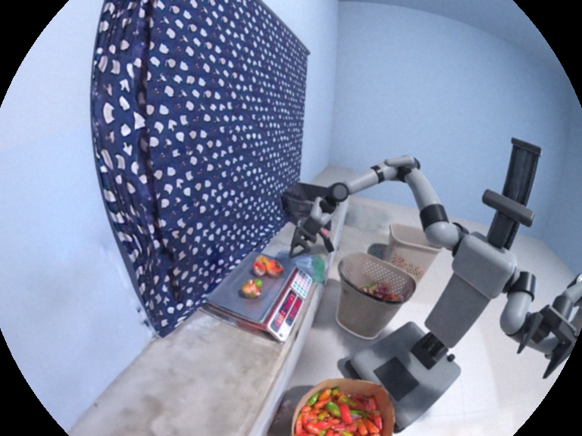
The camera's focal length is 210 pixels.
- From this vantage point, how far off is the plastic basket @ column 355, row 268?
- 1.288 m
- Is the camera more than 0.5 m away from the surface at column 268, row 110? (yes/no)
- yes
- From where the camera is, is the surface at column 291, row 166 the more distant one compared to the surface at column 75, row 197? (yes/no)
- yes
- Report the depth value at the surface at column 113, row 303.
- 0.421 m
